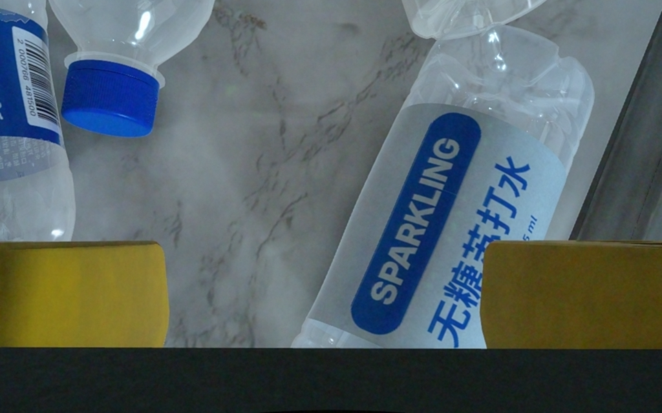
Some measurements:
<question>Is the distance from the camera to the point at x=271, y=250 smaller than the distance from the camera to the point at x=432, y=257? Answer yes or no.</question>
<answer>No.</answer>
<question>Is the distance from the camera to the point at x=649, y=173 smaller than the distance from the camera to the point at x=247, y=298? Answer yes or no.</question>
<answer>No.</answer>
<question>Is the distance from the camera to the point at x=646, y=5 smaller than the distance from the camera to the point at x=83, y=378? Answer yes or no.</question>
<answer>No.</answer>
<question>How far away from the viewer does the point at x=330, y=6 sit?</question>
<answer>26.5 centimeters.</answer>
<question>Please give distance of the point at x=330, y=6 from the point at x=649, y=173.</question>
<answer>15.8 centimeters.</answer>
<question>Report the point-to-point distance between the point at x=271, y=250 and the point at x=432, y=257.</question>
<answer>7.5 centimeters.</answer>
